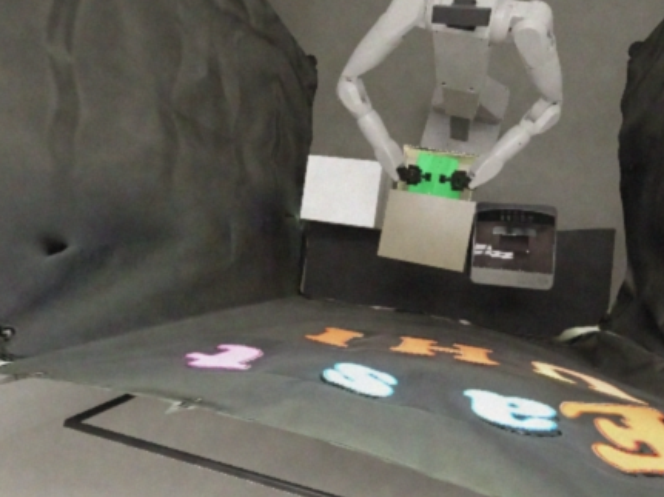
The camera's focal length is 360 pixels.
[request] How far is the dark washing machine lid at [515, 239] to point [489, 214]? [meters] Roughly is fine.
[reply] 0.2 m
[request] What is the distance between the camera and the dark washing machine lid at [515, 239]? [meters] Roughly is fine.
[reply] 1.9 m
[request] Determine whether point [234, 493] is positioned at a distance of less than 3 m from the camera. Reply YES or NO.
[reply] YES
[request] what's the gap in depth from point [515, 139] to point [489, 214]
[meters] Roughly is fine.
[reply] 0.5 m
[request] How far is point [563, 166] to point [598, 97]? [meters] Roughly is fine.
[reply] 0.5 m
[request] What distance is point [353, 254] from the camera at? [meters] Roughly is fine.
[reply] 2.9 m
